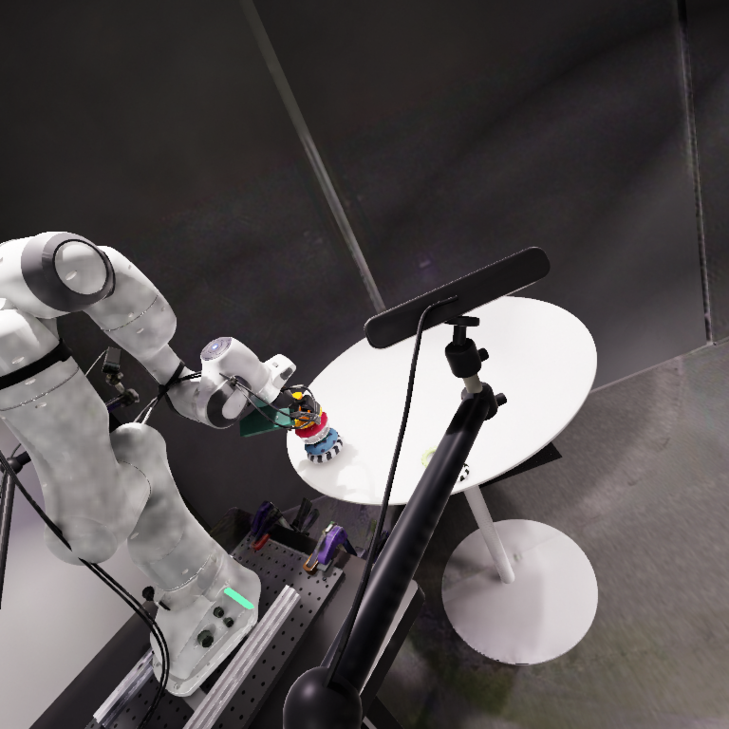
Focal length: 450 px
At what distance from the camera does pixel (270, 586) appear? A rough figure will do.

It's roughly 0.90 m from the lens.

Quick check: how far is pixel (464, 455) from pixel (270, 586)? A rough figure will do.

It's about 0.68 m.

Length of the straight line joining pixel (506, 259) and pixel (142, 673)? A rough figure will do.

The distance is about 0.94 m.

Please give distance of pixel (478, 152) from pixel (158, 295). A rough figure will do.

My estimate is 1.60 m.

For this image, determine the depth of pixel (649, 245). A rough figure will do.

Looks like 2.15 m.

